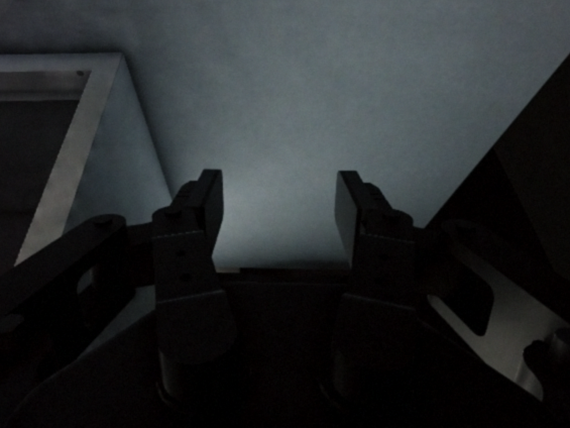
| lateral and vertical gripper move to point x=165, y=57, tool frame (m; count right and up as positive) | -0.092, 0.038 |
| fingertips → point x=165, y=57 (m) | 0.214 |
